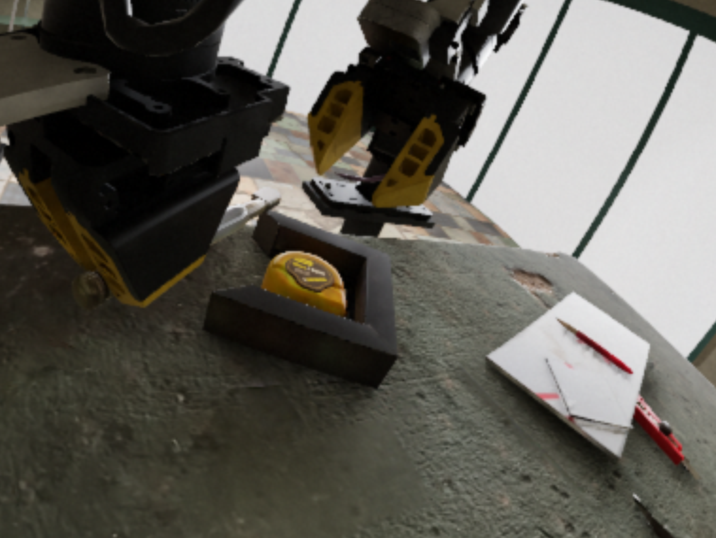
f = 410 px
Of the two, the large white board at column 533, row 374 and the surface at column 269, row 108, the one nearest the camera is the surface at column 269, row 108.
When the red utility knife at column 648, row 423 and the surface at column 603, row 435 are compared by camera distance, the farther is the red utility knife at column 648, row 423.
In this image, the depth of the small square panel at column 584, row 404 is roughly 35.7 cm.
